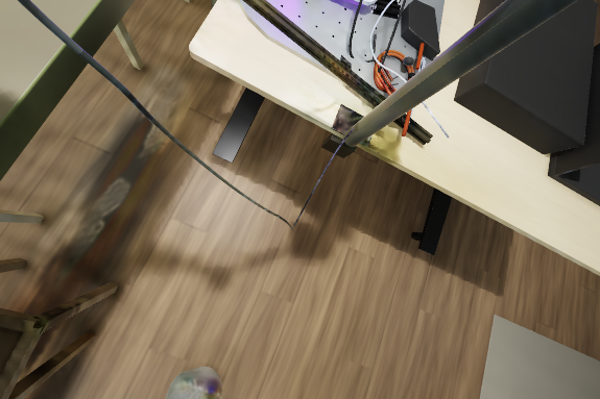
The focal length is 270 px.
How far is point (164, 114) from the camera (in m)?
1.160
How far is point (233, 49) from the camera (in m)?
0.518
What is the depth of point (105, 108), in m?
1.099
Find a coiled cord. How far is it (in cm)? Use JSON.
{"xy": [380, 85], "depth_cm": 57.3}
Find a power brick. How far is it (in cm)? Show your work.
Position in the image: (418, 13)
Endpoints: (400, 32), (437, 27)
Size in the image = √((437 − 400)² + (32 − 27)²) = 37 px
Actual size ≈ 8.4 cm
Depth = focal length × actual size ÷ size in the image = 270 × 8.4 ÷ 37 = 61.3 cm
